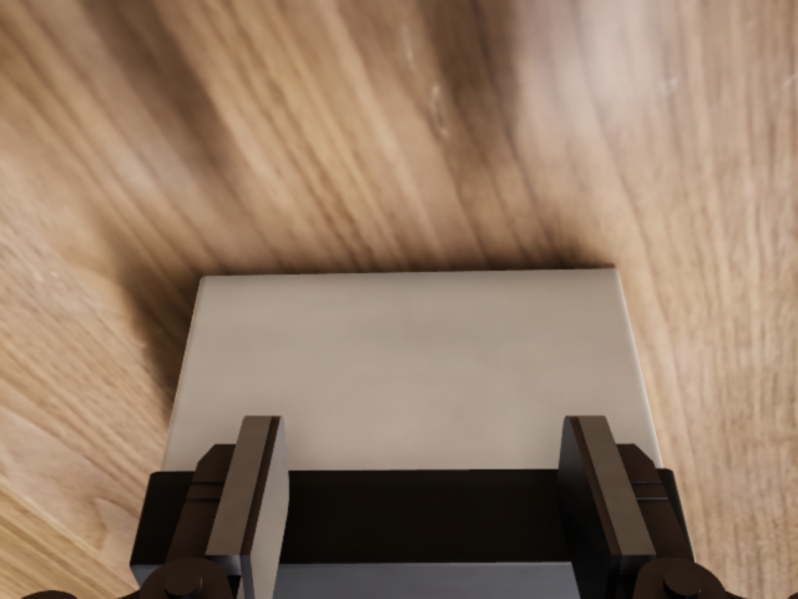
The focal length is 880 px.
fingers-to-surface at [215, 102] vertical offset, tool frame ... up: 5.0 centimetres
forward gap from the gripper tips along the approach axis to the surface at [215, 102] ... 6.2 centimetres
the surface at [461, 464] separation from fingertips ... 2.9 centimetres
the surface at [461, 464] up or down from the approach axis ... down
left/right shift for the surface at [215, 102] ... left: 4.5 centimetres
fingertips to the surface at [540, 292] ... 7.6 centimetres
